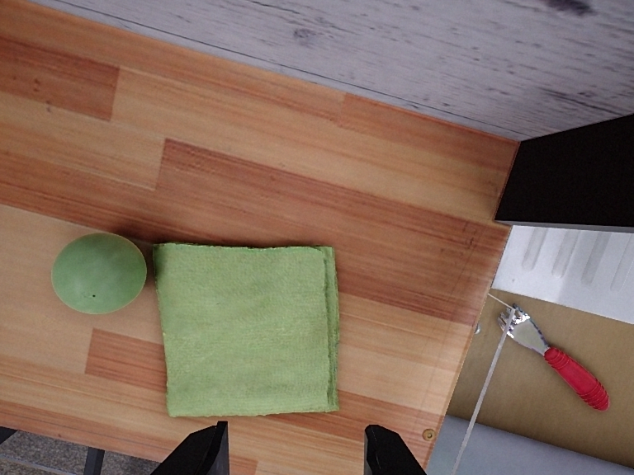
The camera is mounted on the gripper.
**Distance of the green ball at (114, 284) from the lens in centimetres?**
The range from the camera to the green ball at (114, 284) is 15.7 cm.

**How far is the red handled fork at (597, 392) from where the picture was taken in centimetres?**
The scene depth at the red handled fork at (597, 392) is 29.8 cm.

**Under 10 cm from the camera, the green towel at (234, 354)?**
Nope.

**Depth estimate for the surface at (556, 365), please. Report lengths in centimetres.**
The distance between the camera and the surface at (556, 365) comes out to 29.8 cm.

